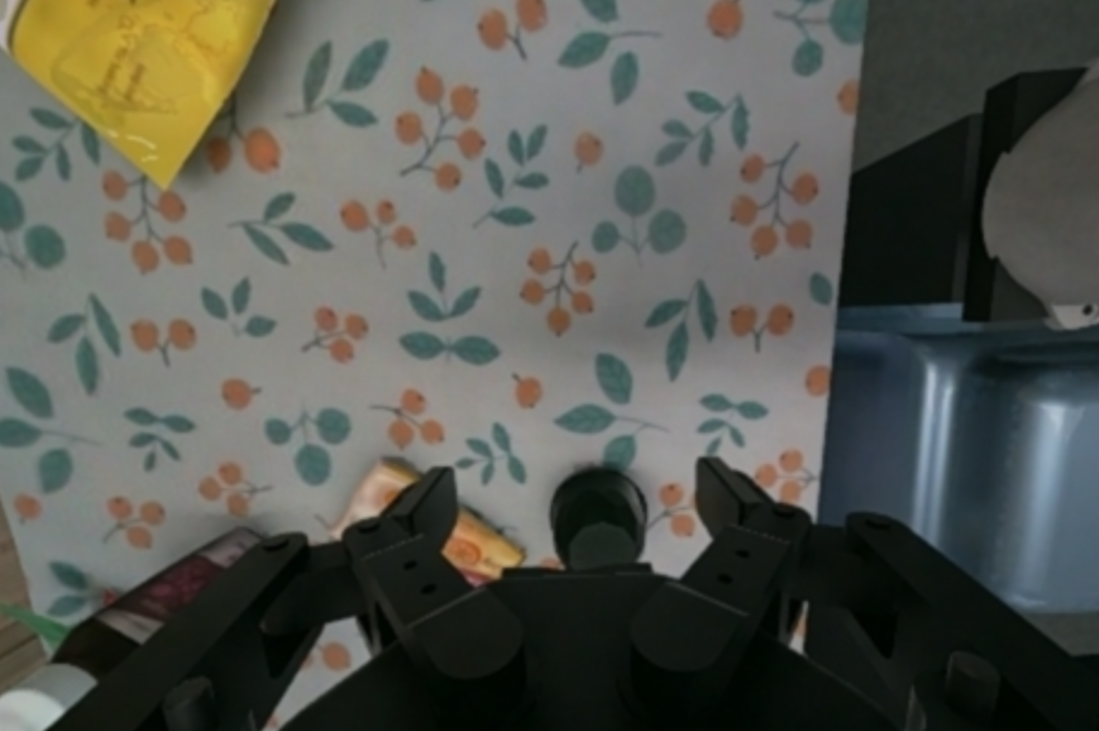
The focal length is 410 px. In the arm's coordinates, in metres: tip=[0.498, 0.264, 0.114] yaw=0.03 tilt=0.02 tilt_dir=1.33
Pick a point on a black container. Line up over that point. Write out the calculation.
Black container: pixel (592, 518)
Going straight down, the gripper lands at: (572, 388)
Gap right in the picture ≈ 0.012 m
Gap up in the picture ≈ -0.083 m
Picture right, in the arm's axes = (cos(yaw), sin(yaw)) = (cos(0.03), sin(0.03)) = (1.000, 0.030)
Picture up, in the arm's axes = (-sin(yaw), cos(yaw)) = (-0.030, 1.000)
Move = gap right × picture right + gap up × picture up = 0.012 × (1.000, 0.030) + (-0.083) × (-0.030, 1.000) = (0.014, -0.083) m
New position = tip + move = (0.498, 0.264) + (0.014, -0.083) = (0.512, 0.181) m
Length of the move = √(0.014² + (-0.083)²) = 0.084 m
Lined up to begin with (within 0.02 m)? 0.084 ≥ 0.02, so no
